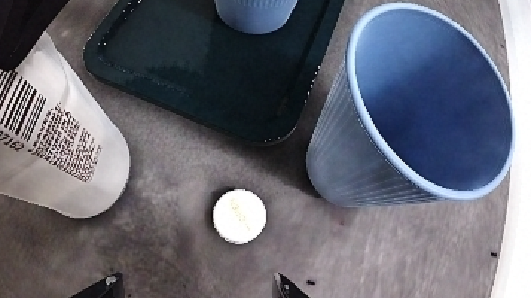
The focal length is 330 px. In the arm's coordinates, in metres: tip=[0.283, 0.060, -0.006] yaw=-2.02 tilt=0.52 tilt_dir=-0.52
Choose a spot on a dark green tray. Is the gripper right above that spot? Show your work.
Dark green tray: pixel (213, 67)
Spot straight below the gripper: (206, 275)
Offset right in the image ≈ 0.003 m
Offset up in the image ≈ 0.132 m
Image right, in the arm's axes = (cos(yaw), sin(yaw)) = (cos(-2.02), sin(-2.02)) = (-0.434, -0.901)
Image up, in the arm's axes = (-sin(yaw), cos(yaw)) = (0.901, -0.434)
Move = offset right * image right + offset up * image up = 0.003 * (-0.434, -0.901) + 0.132 * (0.901, -0.434) = (0.118, -0.060) m
Goal = tip + move = (0.283, 0.060) + (0.118, -0.060) = (0.401, 0.000) m
Distance to move = sqrt(0.118^2 + (-0.060)^2) = 0.132 m
Lined up (within 0.02 m)? 0.132 >= 0.02, so no
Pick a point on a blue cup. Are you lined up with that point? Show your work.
Blue cup: pixel (412, 118)
Spot straight below the gripper: (206, 275)
Offset right in the image ≈ 0.117 m
Offset up in the image ≈ 0.083 m
Image right, in the arm's axes = (cos(yaw), sin(yaw)) = (cos(-2.02), sin(-2.02)) = (-0.434, -0.901)
Image up, in the arm's axes = (-sin(yaw), cos(yaw)) = (0.901, -0.434)
Move = offset right * image right + offset up * image up = 0.117 * (-0.434, -0.901) + 0.083 * (0.901, -0.434) = (0.024, -0.141) m
Goal = tip + move = (0.283, 0.060) + (0.024, -0.141) = (0.307, -0.081) m
Distance to move = sqrt(0.024^2 + (-0.141)^2) = 0.143 m
Lined up (within 0.02 m)? 0.143 >= 0.02, so no
